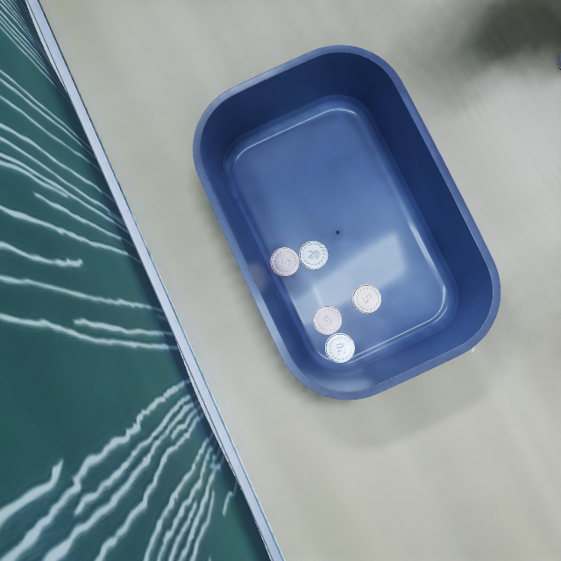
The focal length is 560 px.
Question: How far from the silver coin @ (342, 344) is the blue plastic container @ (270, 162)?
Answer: 6.4 in.

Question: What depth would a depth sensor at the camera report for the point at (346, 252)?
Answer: 18.2 in.

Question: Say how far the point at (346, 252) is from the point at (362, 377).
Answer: 4.1 in.

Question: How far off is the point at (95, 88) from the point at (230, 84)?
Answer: 4.6 in.

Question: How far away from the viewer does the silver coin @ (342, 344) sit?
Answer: 17.8 in.

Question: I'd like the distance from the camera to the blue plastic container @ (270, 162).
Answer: 18.6 in.

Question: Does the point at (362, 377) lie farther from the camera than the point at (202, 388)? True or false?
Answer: False.

